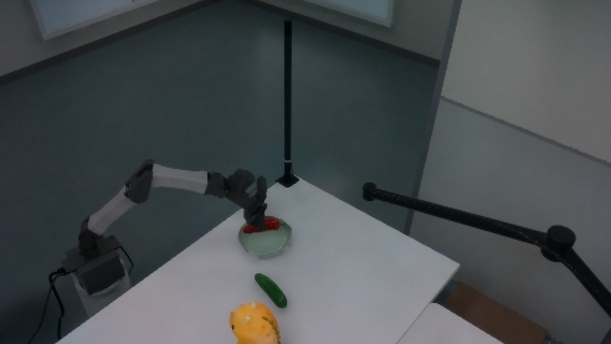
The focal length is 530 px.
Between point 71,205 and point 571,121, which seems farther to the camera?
point 71,205

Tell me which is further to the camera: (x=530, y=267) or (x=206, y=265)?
(x=530, y=267)

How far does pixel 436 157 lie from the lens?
2333mm

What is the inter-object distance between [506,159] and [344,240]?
2.416ft

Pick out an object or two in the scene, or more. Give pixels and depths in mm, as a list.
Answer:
- green cucumber [276,292]: 1703 mm

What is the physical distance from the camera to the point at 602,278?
6.712ft

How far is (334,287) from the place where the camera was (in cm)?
177.4

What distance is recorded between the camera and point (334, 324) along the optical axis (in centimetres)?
165.9

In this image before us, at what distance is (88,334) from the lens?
163.8 cm

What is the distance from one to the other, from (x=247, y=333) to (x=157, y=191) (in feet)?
6.86

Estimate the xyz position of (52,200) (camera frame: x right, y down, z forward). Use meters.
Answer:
(-1.565, 0.177, 3.268)

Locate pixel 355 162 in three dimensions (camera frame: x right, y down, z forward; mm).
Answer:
(340, -67, 3550)

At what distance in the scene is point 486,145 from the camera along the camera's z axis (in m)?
2.12

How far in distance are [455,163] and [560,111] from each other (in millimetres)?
531

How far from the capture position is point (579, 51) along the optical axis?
1.71m

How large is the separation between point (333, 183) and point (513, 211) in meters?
1.38

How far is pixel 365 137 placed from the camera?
12.388 ft

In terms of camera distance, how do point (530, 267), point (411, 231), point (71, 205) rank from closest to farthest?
point (530, 267), point (411, 231), point (71, 205)
